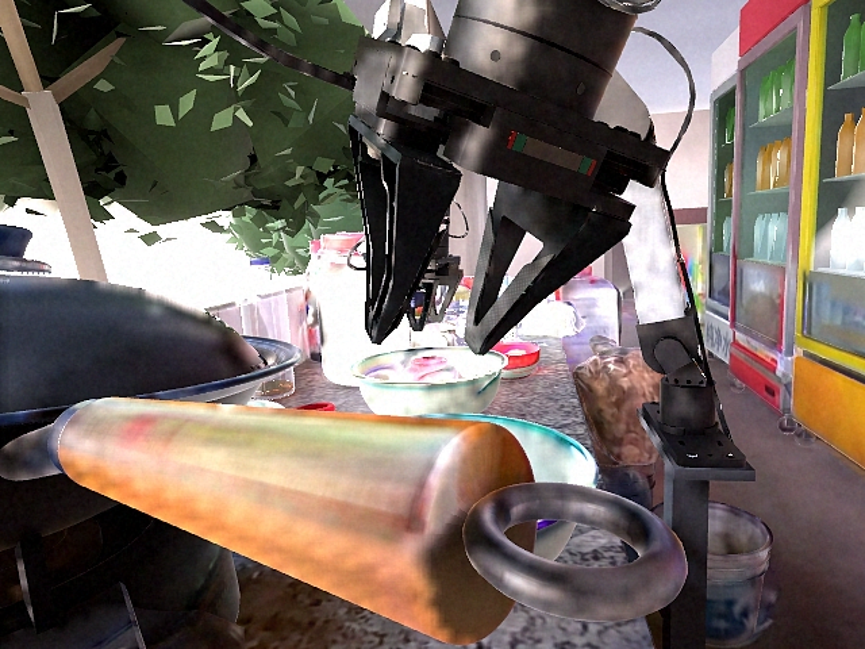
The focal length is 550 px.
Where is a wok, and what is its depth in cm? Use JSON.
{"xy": [414, 503], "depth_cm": 7.5}
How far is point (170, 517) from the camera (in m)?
0.123
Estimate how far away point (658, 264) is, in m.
0.644
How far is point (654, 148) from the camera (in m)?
0.186
